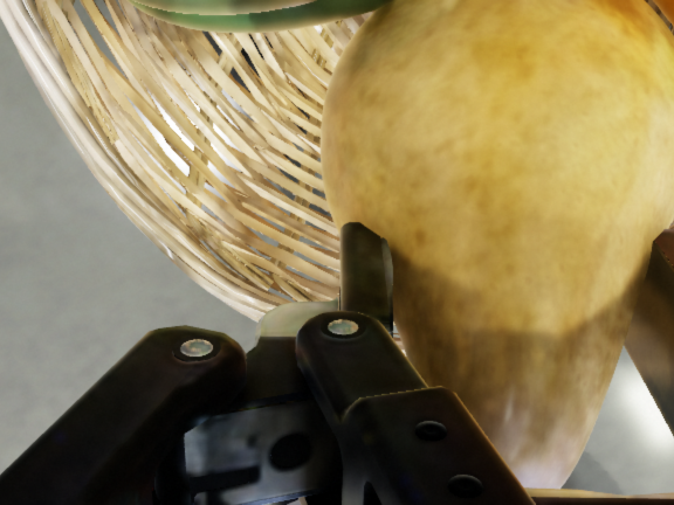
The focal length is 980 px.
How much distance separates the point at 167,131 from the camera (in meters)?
0.196

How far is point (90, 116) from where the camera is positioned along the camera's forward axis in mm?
182

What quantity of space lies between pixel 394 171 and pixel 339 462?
2.00 inches

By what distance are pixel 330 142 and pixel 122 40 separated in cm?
5.2

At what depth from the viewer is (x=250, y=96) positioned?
217 millimetres

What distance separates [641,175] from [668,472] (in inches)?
6.12

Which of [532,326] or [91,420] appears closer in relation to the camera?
[91,420]

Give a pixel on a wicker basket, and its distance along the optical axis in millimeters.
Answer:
[54, 61], 176 millimeters

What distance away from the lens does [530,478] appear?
140mm

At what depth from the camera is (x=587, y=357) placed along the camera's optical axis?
0.474 feet

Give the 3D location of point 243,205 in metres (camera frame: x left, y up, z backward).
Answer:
(0.020, 0.010, -0.206)

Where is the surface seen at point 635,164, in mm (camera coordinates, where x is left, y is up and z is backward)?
(-47, 14, -154)

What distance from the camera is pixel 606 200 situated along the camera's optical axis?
0.150 meters

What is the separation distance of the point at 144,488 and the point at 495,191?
0.071 metres

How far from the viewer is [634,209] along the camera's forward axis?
15.4cm

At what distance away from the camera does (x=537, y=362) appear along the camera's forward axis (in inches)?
5.52

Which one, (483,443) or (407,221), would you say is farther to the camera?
(407,221)
